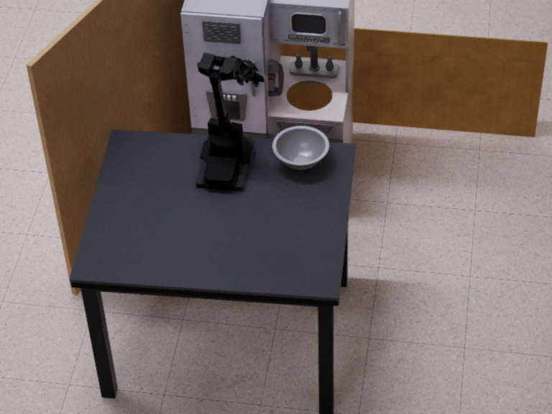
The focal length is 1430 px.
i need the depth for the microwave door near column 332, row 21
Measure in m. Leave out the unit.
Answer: 4.50
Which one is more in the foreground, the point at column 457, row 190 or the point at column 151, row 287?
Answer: point at column 151, row 287
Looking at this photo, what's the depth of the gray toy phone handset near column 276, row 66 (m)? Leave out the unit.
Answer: 4.57
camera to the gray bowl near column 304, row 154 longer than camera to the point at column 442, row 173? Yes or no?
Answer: No.
